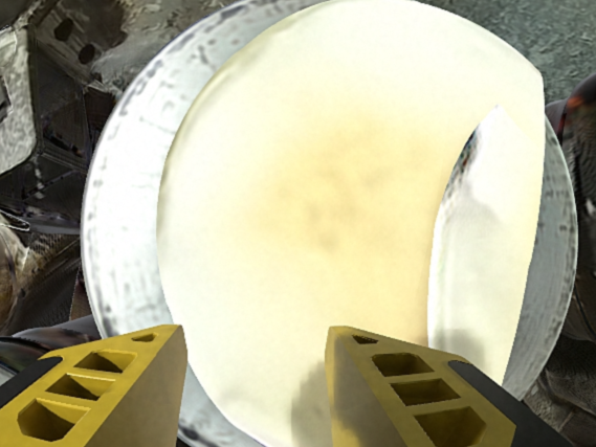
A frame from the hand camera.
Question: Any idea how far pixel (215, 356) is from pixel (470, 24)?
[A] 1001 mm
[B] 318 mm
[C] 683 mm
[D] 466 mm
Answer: B

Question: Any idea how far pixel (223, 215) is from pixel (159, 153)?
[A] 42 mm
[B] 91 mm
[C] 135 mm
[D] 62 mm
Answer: D

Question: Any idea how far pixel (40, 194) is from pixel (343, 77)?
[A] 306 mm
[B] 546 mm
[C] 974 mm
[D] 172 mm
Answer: C

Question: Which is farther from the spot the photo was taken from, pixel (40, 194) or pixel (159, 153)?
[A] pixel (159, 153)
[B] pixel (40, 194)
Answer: B

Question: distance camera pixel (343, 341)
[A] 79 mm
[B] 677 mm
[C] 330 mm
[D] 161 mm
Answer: A

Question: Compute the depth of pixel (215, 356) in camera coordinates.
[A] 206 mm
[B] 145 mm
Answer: A

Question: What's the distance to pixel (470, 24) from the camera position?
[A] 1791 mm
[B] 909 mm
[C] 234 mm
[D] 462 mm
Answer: C

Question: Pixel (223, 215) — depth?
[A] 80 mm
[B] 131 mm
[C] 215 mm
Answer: C

